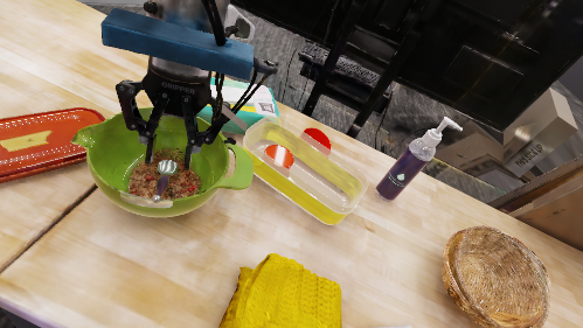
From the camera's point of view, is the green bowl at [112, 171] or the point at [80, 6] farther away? the point at [80, 6]
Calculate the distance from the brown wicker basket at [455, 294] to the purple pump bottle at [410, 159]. 9.3in
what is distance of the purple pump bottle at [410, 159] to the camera 23.2in
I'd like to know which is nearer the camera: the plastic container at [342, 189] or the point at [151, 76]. the point at [151, 76]
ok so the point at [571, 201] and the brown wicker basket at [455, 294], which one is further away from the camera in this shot the point at [571, 201]
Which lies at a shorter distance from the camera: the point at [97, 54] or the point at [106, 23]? the point at [106, 23]
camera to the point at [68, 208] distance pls 17.7in
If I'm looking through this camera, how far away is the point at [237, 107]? 17.6in
